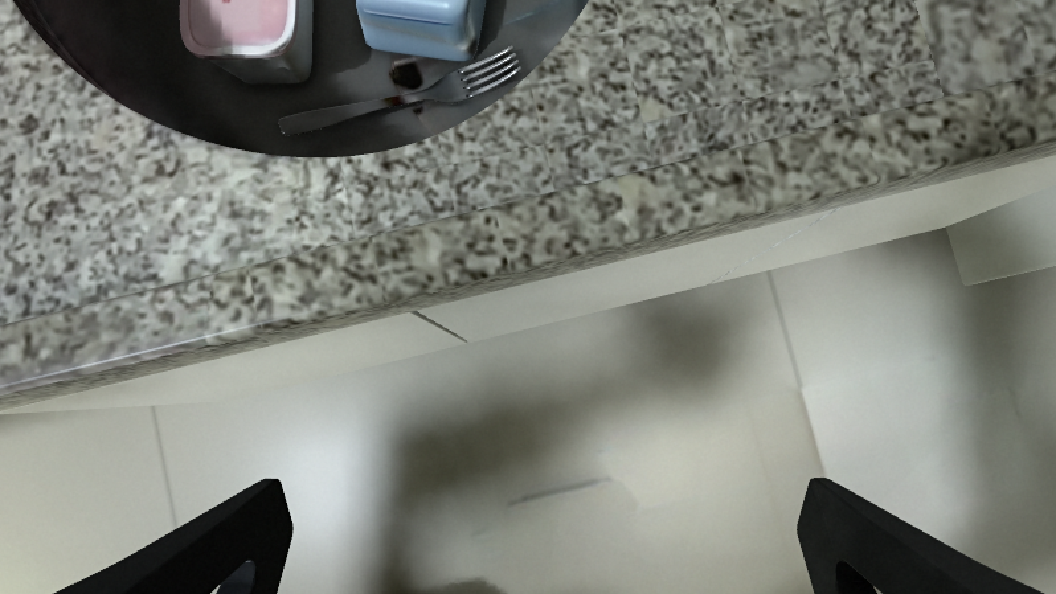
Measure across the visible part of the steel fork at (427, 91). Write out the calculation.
True span ≈ 16.1 cm
Edges: (290, 134), (517, 64)
Span in the image = √((517 - 290)² + (134 - 64)²) = 238 px
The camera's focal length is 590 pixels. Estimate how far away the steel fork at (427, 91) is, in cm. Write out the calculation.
Distance = focal length · true span / span in the image = 590 · 16.1 / 238 = 39.9 cm
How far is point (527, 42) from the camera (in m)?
0.42
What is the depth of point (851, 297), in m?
1.05
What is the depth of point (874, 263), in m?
1.05
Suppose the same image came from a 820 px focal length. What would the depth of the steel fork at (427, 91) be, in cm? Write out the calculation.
Distance = focal length · true span / span in the image = 820 · 16.1 / 238 = 55.5 cm
